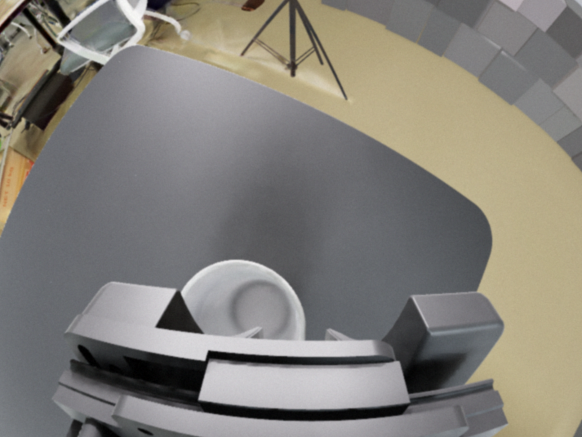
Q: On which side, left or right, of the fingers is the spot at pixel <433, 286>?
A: right
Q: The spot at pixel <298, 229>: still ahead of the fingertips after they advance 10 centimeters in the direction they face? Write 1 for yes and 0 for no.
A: 1
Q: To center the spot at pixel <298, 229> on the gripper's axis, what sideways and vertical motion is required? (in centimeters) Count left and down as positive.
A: [-0.1, 1.5]
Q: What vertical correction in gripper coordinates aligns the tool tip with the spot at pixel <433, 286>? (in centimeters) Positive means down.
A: 6.5
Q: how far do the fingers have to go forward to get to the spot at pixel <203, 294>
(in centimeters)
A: 3.8
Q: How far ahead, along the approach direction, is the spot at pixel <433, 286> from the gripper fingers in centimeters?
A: 11.6
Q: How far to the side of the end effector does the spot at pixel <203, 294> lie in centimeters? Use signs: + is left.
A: 6.8
